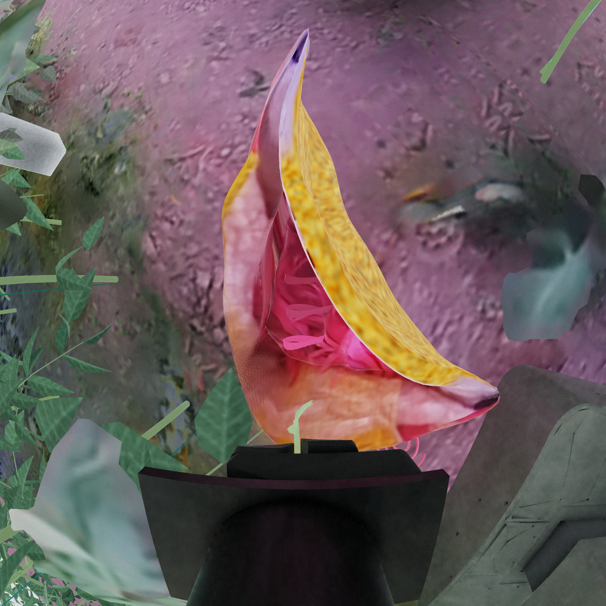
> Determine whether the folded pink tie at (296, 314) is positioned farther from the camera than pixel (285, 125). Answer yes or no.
yes
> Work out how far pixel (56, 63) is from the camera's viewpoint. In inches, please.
24.3in
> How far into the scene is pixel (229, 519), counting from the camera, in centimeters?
8.0cm
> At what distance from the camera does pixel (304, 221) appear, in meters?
0.176m
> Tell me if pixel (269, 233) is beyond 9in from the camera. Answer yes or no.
yes
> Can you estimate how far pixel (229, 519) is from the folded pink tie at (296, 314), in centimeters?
30.9cm
